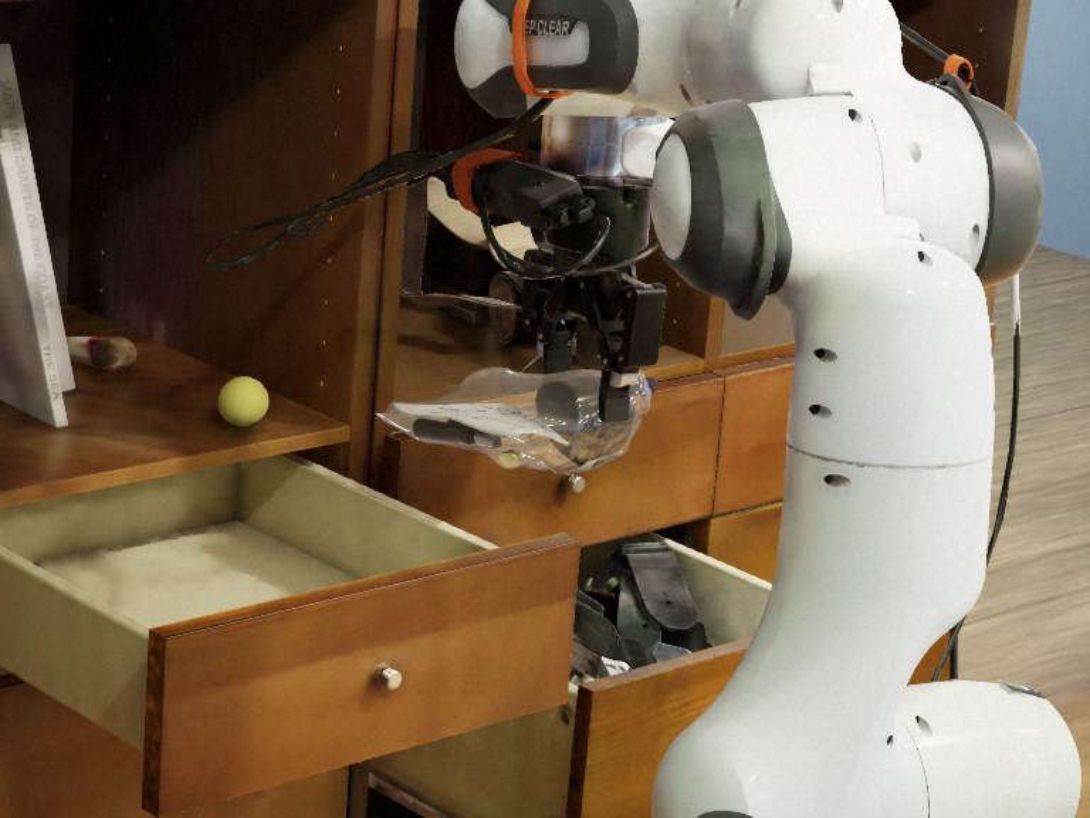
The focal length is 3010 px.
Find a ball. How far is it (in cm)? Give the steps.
Location: (250, 409)
Opposite edges: (218, 401), (268, 401)
Apparent size = 268 - 218 = 50 px
True size ≈ 3.6 cm
Depth = focal length · true size / apparent size = 3010 · 3.6 / 50 = 216.7 cm
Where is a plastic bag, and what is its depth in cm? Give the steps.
Location: (518, 433)
Opposite edges: (379, 417), (641, 422)
Apparent size = √((641 - 379)² + (422 - 417)²) = 262 px
True size ≈ 18.9 cm
Depth = focal length · true size / apparent size = 3010 · 18.9 / 262 = 217.1 cm
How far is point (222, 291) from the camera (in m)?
2.35
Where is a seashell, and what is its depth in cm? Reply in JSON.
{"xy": [114, 348], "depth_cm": 231.0}
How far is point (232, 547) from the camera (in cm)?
227.1
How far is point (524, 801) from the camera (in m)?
2.25
